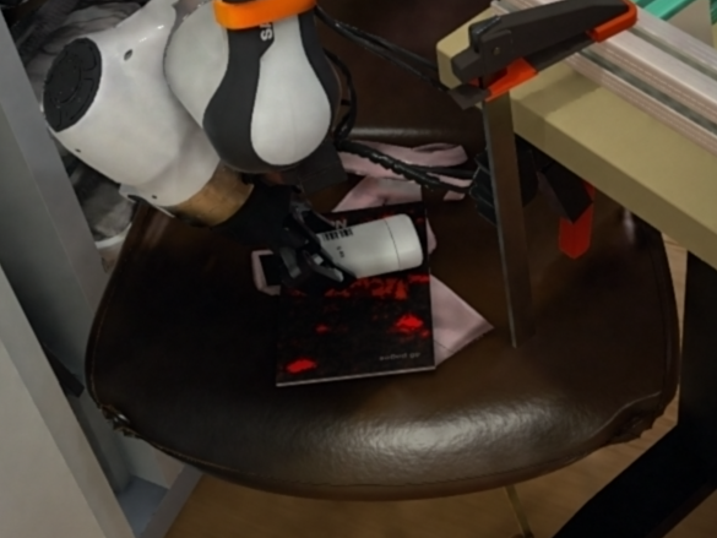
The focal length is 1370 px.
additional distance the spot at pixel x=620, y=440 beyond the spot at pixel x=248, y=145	0.22 m
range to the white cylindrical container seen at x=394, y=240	1.23 m
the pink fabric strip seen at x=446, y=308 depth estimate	1.24 m
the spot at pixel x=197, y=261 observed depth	1.31 m
